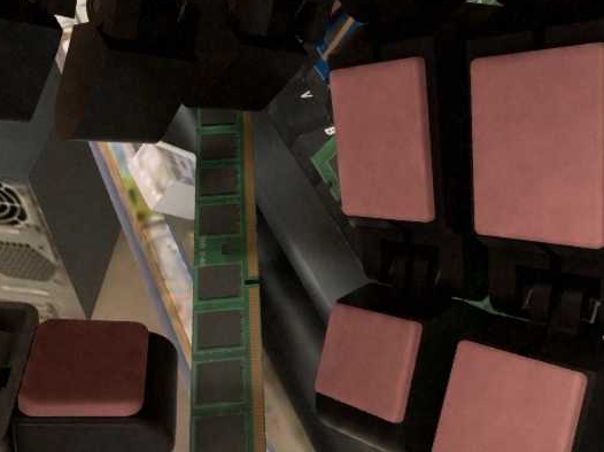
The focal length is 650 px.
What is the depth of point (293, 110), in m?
0.223
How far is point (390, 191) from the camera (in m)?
0.122
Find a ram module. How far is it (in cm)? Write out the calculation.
Location: (235, 356)
Edges: (193, 299), (259, 299)
Apparent size = 259 − 193 = 66 px
True size ≈ 1.8 cm
Depth = focal length × true size / apparent size = 650 × 1.8 / 66 = 17.7 cm
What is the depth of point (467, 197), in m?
0.121
